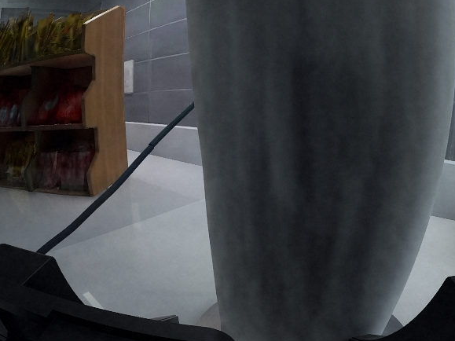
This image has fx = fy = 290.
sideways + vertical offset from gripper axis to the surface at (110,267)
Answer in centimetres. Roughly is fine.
15 left, then 7 down

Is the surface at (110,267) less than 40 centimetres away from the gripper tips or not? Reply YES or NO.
YES

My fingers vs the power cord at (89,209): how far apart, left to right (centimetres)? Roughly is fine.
18 left

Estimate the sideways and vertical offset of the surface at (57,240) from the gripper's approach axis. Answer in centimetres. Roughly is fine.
20 left, then 2 down

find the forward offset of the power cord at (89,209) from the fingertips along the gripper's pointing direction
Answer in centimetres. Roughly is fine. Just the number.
14

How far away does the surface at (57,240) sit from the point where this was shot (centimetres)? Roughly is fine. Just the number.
25

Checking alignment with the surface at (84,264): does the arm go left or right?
left

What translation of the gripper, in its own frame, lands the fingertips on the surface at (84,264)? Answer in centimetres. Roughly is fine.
19 left, then 7 down, then 12 forward

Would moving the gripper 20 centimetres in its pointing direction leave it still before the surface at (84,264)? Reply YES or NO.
NO

